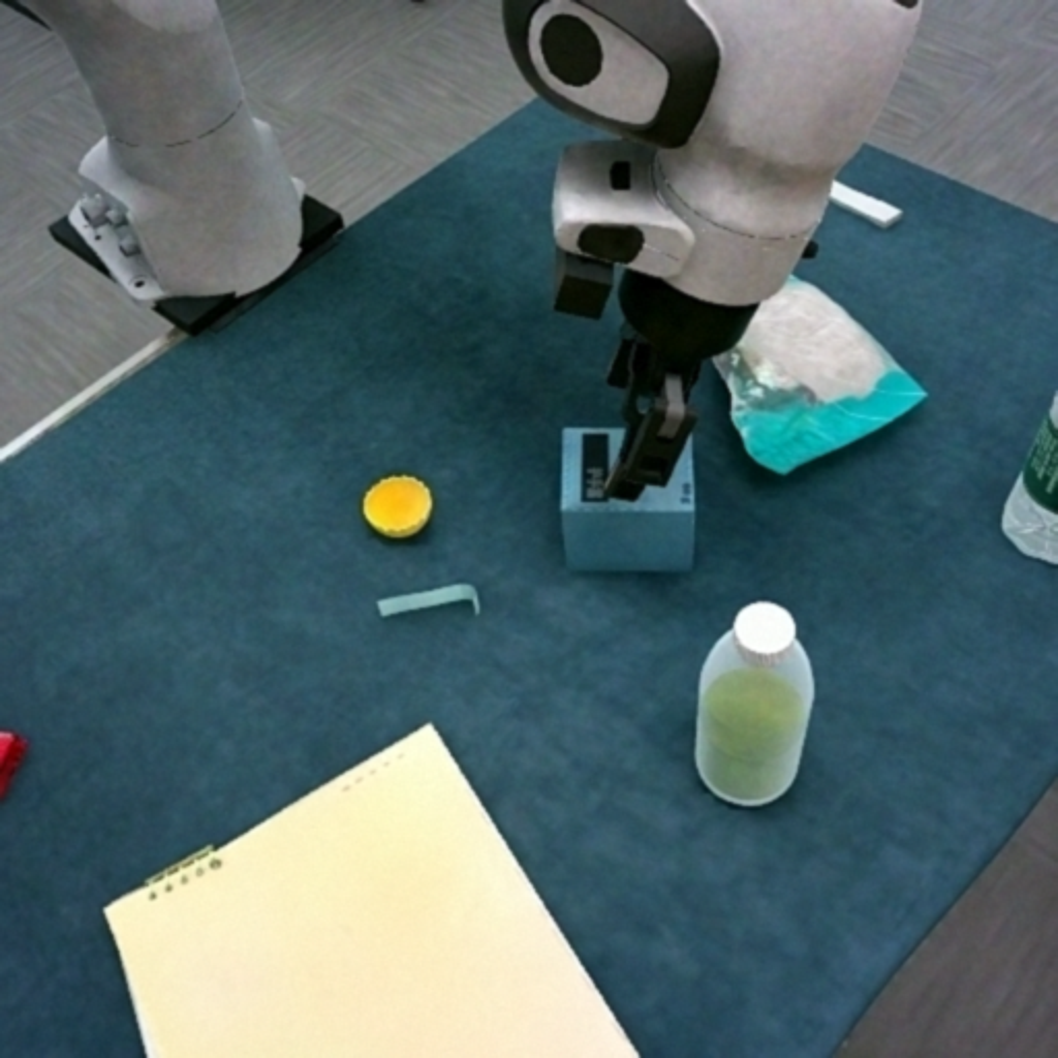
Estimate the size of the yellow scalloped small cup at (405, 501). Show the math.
True span ≈ 4.5 cm
Edge pixels: (369, 520), (427, 491)
Span in the image = √((427 − 369)² + (520 − 491)²) = 65 px
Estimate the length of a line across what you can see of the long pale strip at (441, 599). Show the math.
True span ≈ 6.4 cm
Edge pixels: (382, 601), (477, 599)
Span in the image = √((477 − 382)² + (601 − 599)²) = 95 px
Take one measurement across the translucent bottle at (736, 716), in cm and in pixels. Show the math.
True span ≈ 5.8 cm
Edge pixels: (698, 710), (805, 728)
Span in the image = √((805 − 698)² + (728 − 710)²) = 109 px
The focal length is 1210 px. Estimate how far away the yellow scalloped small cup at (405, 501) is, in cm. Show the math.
Depth = focal length × true span / span in the image = 1210 × 4.5 / 65 = 83.8 cm
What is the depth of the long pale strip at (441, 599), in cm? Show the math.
Depth = focal length × true span / span in the image = 1210 × 6.4 / 95 = 81.5 cm
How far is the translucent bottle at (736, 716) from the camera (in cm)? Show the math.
Depth = focal length × true span / span in the image = 1210 × 5.8 / 109 = 64.4 cm
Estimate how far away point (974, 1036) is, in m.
1.321
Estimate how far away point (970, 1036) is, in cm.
132.2
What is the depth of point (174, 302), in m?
1.001
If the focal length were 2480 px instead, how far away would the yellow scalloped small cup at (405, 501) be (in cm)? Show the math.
Depth = focal length × true span / span in the image = 2480 × 4.5 / 65 = 171.7 cm
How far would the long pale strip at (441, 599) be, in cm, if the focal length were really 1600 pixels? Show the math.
Depth = focal length × true span / span in the image = 1600 × 6.4 / 95 = 107.8 cm
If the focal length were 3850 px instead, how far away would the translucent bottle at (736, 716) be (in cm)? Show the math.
Depth = focal length × true span / span in the image = 3850 × 5.8 / 109 = 204.9 cm
